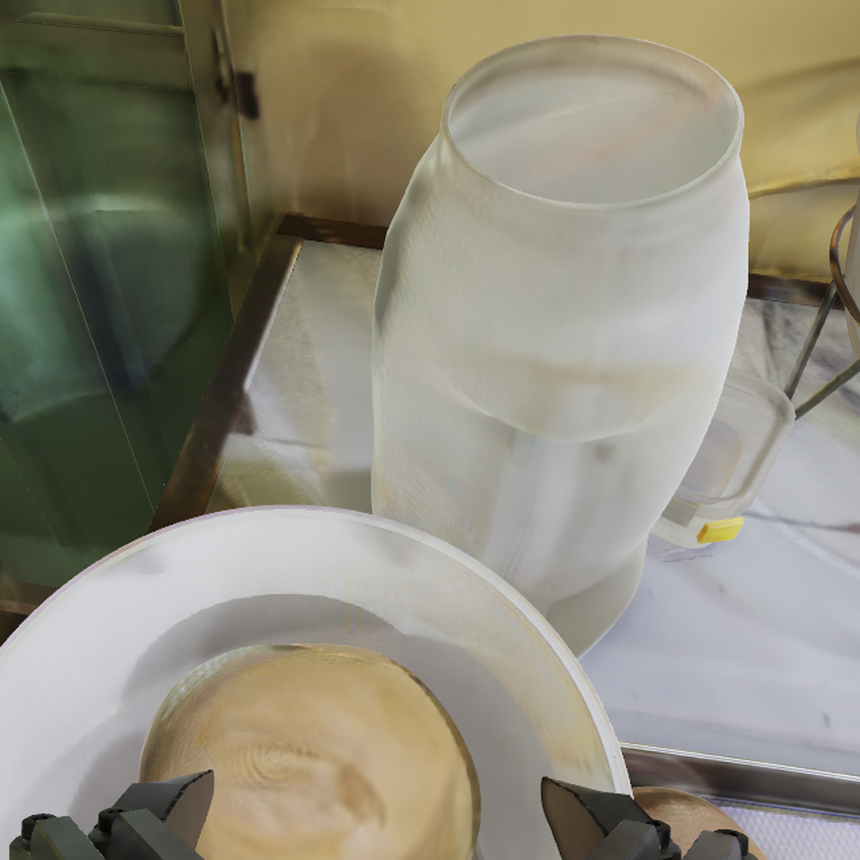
Estimate the distance between the fingertips and the translucent white plastic jug located at <584, 223>.
(a) 17 cm (b) 69 cm (c) 44 cm (d) 28 cm
Answer: a
Determine if the end effector, advanced 4.2 cm along its pointing direction, would still be short of point <253, 565>.
(a) No (b) Yes
Answer: b
Forward distance along the tool axis, fingertips to the dark wire bowl stand located at <843, 293>?
(a) 12 cm (b) 18 cm (c) 27 cm
Answer: c
How much do the fingers need to go left or right to get in line with the dark wire bowl stand located at <843, 293>?
(a) right: 28 cm (b) left: 28 cm
Answer: a
Shift needed to aim at point <592, 633>, excluding any forward motion?
(a) right: 12 cm and up: 1 cm (b) left: 12 cm and up: 1 cm
Answer: a
